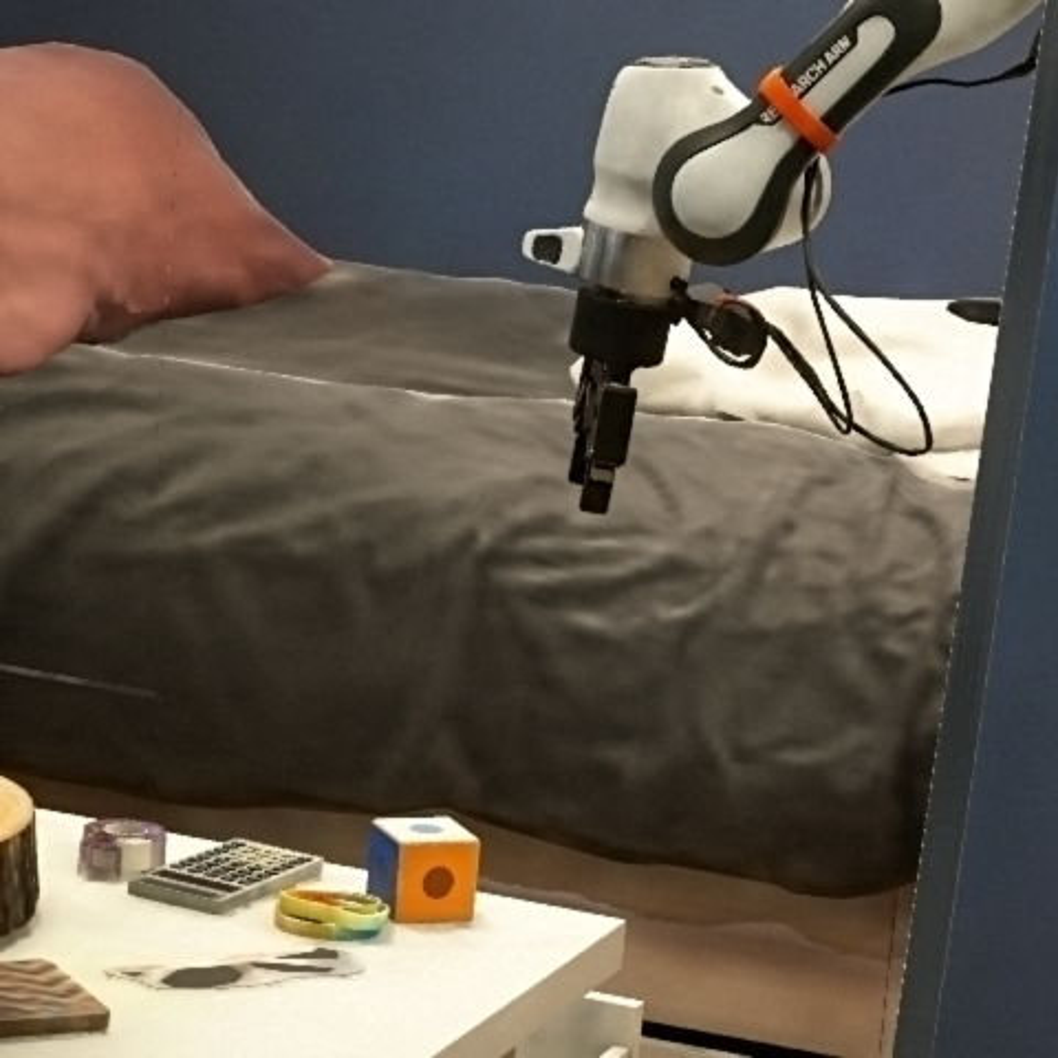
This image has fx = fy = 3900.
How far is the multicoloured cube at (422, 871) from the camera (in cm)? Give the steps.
Real size: about 7.5 cm
Edges: (368, 871), (478, 871)
Size in pixels = 478 - 368 = 110 px
Depth = focal length * real size / size in pixels = 3900 * 7.5 / 110 = 265.9 cm
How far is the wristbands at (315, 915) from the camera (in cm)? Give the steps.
Real size: about 7.3 cm
Edges: (273, 915), (387, 915)
Size in pixels = 387 - 273 = 114 px
Depth = focal length * real size / size in pixels = 3900 * 7.3 / 114 = 249.7 cm
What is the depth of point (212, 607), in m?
3.93
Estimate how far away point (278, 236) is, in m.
4.70
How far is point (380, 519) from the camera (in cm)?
390.4
